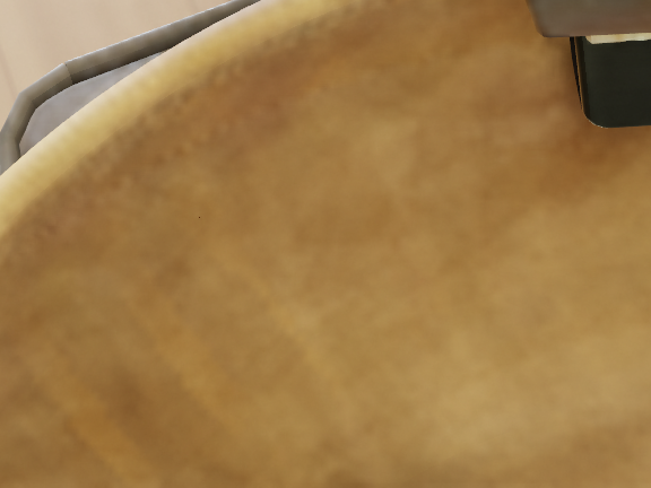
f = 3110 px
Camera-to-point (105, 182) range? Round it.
approx. 47 centimetres

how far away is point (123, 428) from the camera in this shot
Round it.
approx. 50 centimetres

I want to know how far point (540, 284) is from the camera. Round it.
approx. 52 centimetres

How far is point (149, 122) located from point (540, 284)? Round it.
approx. 9 centimetres

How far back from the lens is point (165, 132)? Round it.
approx. 47 centimetres

